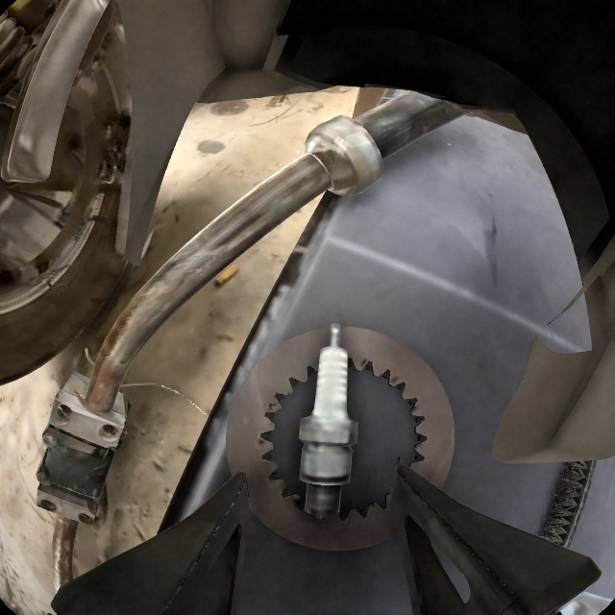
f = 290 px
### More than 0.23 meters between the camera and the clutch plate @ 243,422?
Nope.

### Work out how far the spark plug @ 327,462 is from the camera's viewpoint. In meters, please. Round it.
0.09 meters.

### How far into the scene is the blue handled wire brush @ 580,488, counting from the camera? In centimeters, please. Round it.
8 centimeters.

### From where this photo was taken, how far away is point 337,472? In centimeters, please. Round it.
9 centimeters.

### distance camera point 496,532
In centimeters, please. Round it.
4 centimeters.

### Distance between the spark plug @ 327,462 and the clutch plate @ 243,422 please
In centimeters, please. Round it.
4 centimeters.

